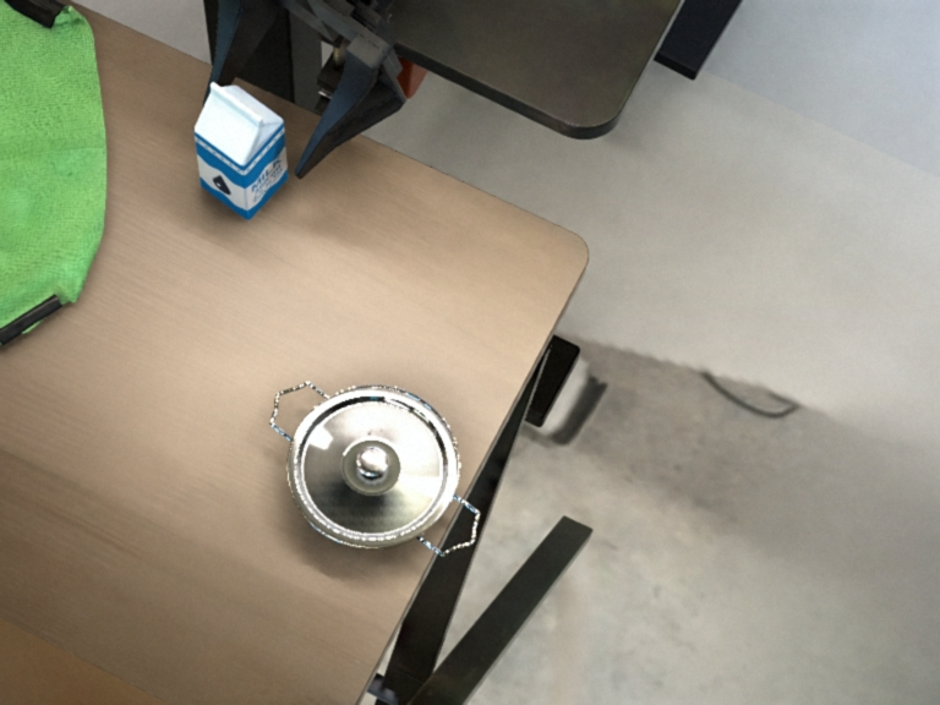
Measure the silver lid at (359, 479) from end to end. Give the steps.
Actual size ≈ 9.8 cm
Opposite edges: (313, 526), (430, 409)
Apparent size = √((430 − 313)² + (526 − 409)²) = 165 px
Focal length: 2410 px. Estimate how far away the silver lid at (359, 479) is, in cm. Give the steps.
Distance from the camera = focal length × actual size / apparent size = 2410 × 9.8 / 165 = 143.1 cm
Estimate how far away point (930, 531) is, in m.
2.19
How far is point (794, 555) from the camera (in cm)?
217.7
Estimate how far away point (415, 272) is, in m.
1.48
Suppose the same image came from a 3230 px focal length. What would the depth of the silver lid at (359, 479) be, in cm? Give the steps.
Distance from the camera = focal length × actual size / apparent size = 3230 × 9.8 / 165 = 191.8 cm
